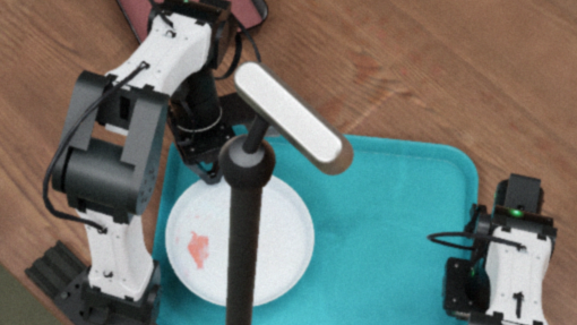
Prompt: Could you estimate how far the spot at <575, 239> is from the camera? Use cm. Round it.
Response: 178

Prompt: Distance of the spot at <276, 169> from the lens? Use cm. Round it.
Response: 182

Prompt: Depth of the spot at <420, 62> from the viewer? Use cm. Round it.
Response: 190

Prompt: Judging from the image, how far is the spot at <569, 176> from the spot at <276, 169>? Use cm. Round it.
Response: 39

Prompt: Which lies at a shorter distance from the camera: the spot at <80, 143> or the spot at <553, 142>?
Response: spot at <80, 143>

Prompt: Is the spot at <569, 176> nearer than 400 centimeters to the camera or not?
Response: Yes.

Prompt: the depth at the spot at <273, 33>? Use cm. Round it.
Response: 191

